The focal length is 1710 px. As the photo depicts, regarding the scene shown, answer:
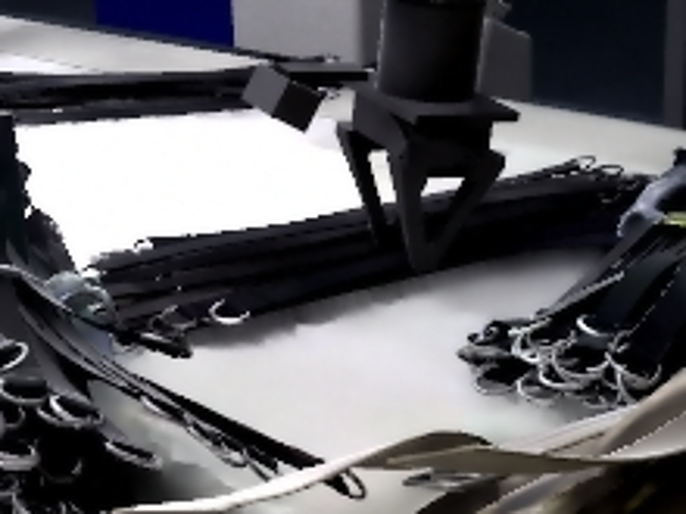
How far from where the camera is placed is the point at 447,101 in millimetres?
953

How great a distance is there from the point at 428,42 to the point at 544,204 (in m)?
0.180

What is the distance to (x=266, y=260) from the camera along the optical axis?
101.5cm

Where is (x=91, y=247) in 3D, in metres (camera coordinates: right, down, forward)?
(-0.160, -0.006, 1.085)

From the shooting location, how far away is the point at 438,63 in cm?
94.4

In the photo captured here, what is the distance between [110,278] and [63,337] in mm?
192

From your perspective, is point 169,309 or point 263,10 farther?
point 263,10

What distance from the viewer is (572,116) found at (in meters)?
1.311

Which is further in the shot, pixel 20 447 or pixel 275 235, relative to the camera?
pixel 275 235

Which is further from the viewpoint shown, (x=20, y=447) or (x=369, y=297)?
(x=369, y=297)

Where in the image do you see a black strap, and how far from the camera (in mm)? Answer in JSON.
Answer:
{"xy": [160, 266], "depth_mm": 1010}

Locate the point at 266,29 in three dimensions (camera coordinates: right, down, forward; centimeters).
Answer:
(-7.7, -22.9, 171.1)

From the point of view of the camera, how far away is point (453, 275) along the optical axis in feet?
3.351

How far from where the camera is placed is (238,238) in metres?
1.036

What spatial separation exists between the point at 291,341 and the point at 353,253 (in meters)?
0.100

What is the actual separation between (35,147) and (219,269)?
1.110ft

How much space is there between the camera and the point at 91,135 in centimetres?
131.2

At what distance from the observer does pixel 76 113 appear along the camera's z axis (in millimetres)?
1346
